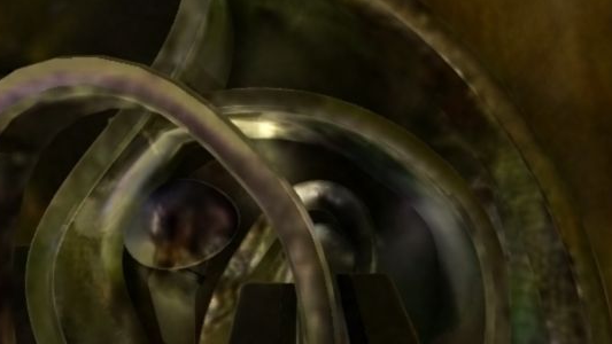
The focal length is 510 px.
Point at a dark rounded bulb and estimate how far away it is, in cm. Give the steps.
Position in the image: (209, 224)
Edge pixels: (157, 268), (210, 184)
Span in the image = sqrt((210 - 157)^2 + (268 - 184)^2) = 99 px
Physical span: about 2.9 cm
Distance from the camera = focal length * physical span / span in the image = 510 * 2.9 / 99 = 14.9 cm
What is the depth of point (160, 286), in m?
0.154
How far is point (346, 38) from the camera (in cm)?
13.6
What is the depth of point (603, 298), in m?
0.125
